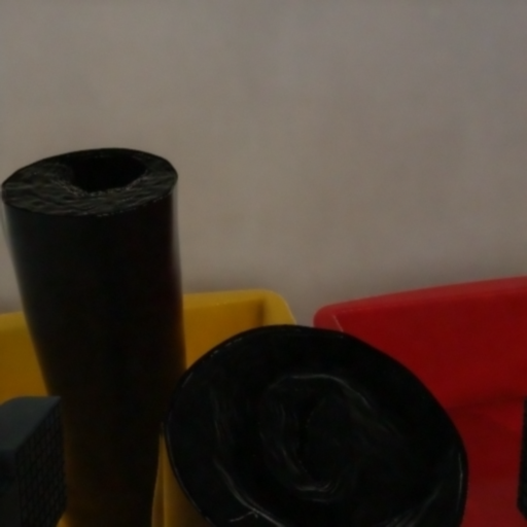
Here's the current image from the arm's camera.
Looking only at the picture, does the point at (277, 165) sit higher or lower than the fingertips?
Higher.
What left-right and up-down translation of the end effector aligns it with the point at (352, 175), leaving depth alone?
Right 3.8 cm, then up 3.6 cm.
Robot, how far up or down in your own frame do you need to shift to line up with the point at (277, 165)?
Up 4.1 cm.
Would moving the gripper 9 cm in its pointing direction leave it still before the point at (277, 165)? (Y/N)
Y.
